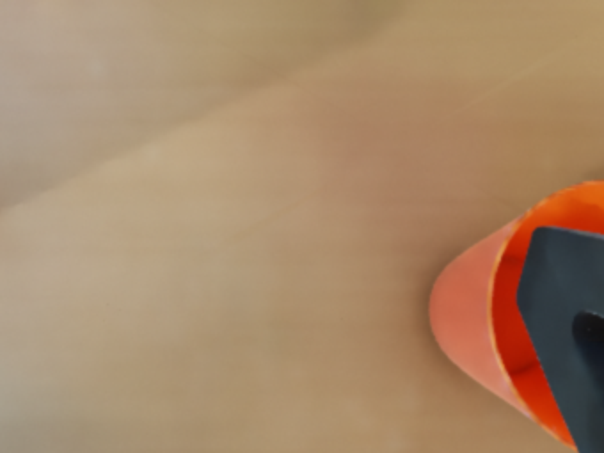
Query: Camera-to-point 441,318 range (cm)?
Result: About 21.2 cm.
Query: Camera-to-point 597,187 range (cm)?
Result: About 16.7 cm.
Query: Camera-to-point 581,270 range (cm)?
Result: About 7.9 cm.
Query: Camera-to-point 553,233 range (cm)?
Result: About 8.5 cm.
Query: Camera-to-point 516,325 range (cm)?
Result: About 24.0 cm.
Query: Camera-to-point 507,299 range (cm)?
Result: About 24.1 cm.
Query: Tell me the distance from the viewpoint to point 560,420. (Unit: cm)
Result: About 18.5 cm.
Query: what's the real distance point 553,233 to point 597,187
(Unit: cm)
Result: About 9.5 cm.
